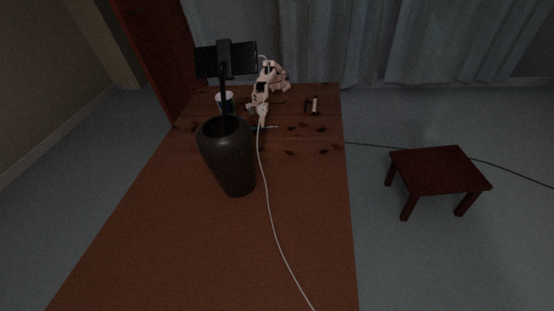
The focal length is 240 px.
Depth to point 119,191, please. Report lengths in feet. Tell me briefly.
6.1ft or so.

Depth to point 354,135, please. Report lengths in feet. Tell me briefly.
6.7ft or so.

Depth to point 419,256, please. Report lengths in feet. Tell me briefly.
4.3ft or so.

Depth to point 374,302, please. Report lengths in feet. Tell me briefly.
3.9ft or so.

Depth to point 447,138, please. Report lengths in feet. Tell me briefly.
6.3ft or so.

